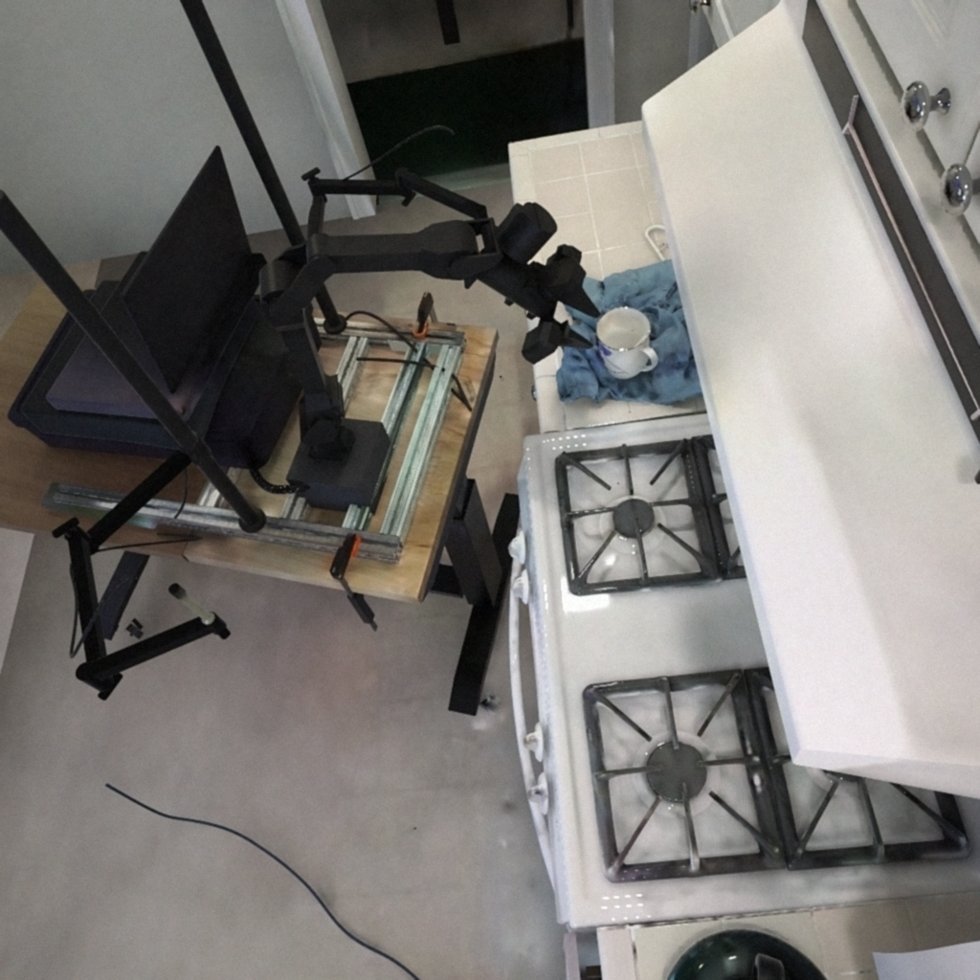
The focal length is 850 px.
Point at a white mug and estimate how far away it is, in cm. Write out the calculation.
Pixel: (634, 360)
Endpoints: (617, 308), (633, 376)
Size in the image = √((633 − 617)² + (376 − 308)²) = 70 px
Actual size ≈ 11.9 cm
Depth = focal length × actual size ÷ size in the image = 850 × 11.9 ÷ 70 = 144.5 cm
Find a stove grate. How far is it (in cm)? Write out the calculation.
Pixel: (602, 799)
Endpoints: (671, 675), (694, 877)
Size in the image = √((694 − 671)² + (877 − 675)²) = 203 px
Actual size ≈ 26.2 cm
Depth = focal length × actual size ÷ size in the image = 850 × 26.2 ÷ 203 = 109.7 cm
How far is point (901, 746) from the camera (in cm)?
50.0
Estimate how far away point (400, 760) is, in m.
2.128
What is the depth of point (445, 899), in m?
1.949
